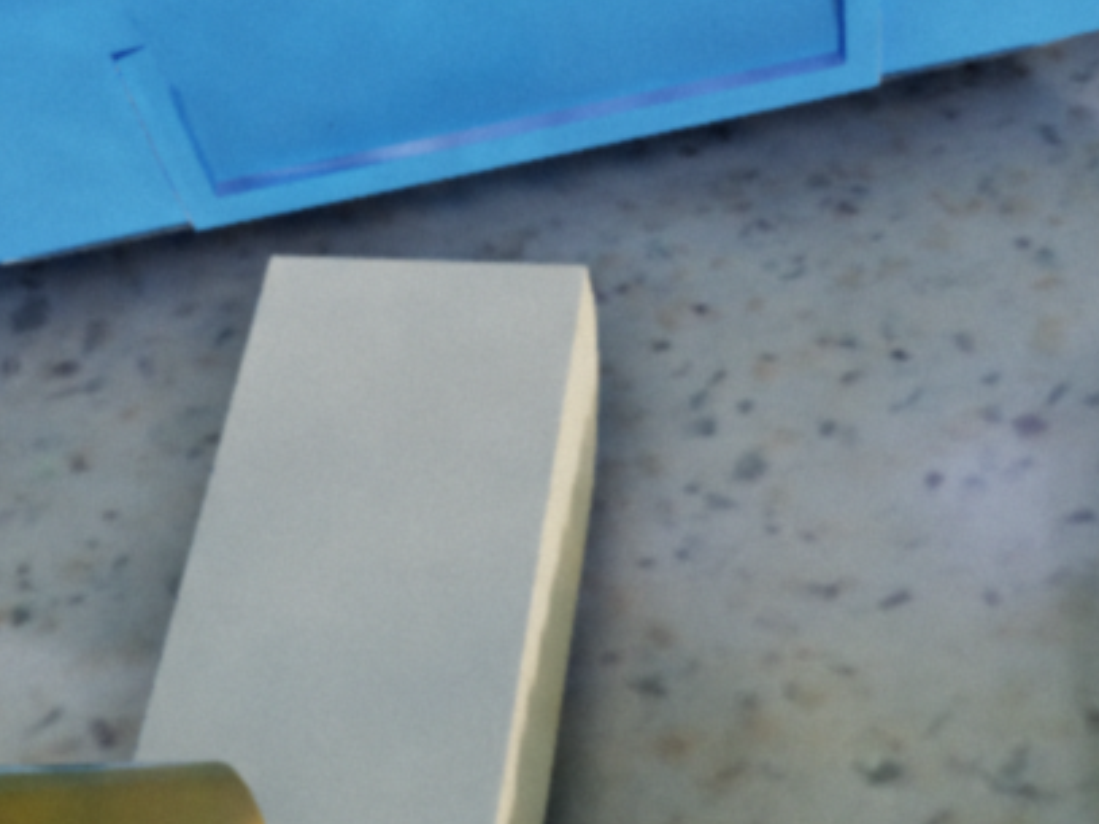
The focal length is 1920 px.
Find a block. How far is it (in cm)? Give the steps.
Pixel: (411, 498)
Opposite edges: (189, 558), (575, 616)
Size in pixels = √((575 - 189)² + (616 - 558)²) = 390 px
Physical size ≈ 3.5 cm
Depth = focal length · physical size / size in pixels = 1920 · 3.5 / 390 = 17.2 cm
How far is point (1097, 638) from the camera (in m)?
0.184
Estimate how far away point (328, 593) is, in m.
0.167
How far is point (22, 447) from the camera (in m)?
0.208
